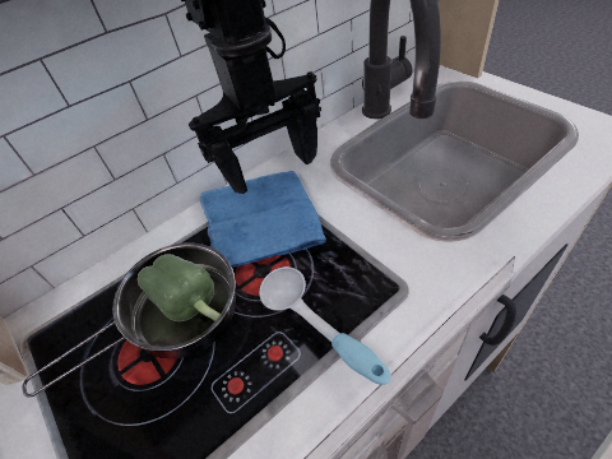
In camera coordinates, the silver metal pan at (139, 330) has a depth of 33.1 centimetres.
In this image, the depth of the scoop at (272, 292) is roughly 33.7 centimetres.
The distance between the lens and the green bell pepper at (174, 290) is 30.2 centimetres.
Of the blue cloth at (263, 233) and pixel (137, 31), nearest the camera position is pixel (137, 31).
